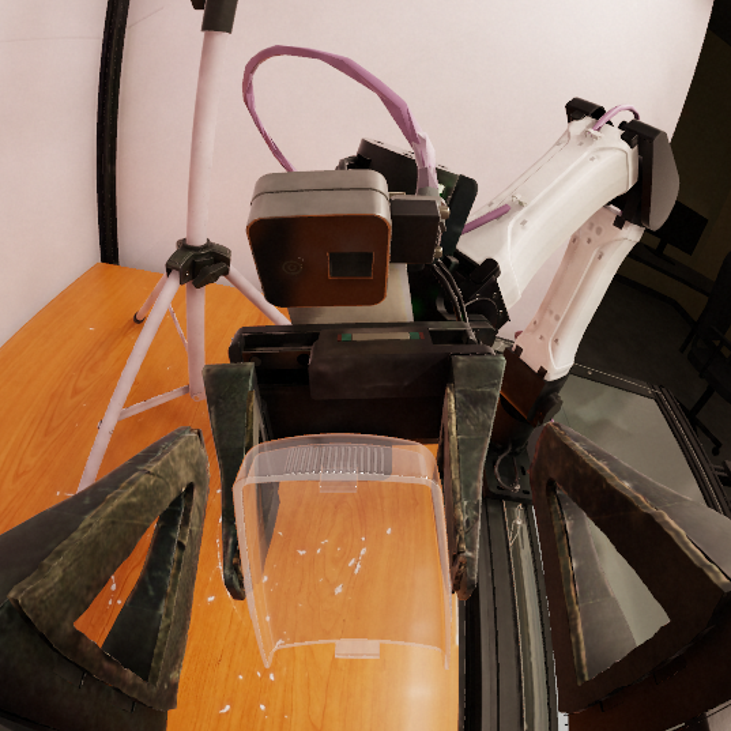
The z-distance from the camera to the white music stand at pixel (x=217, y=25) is twenty-three centimetres.
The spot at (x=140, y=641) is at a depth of seven centimetres.
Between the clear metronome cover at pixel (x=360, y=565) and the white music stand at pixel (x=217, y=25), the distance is thirty-four centimetres.
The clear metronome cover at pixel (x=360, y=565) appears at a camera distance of twelve centimetres.
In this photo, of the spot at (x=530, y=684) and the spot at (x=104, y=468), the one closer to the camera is the spot at (x=530, y=684).
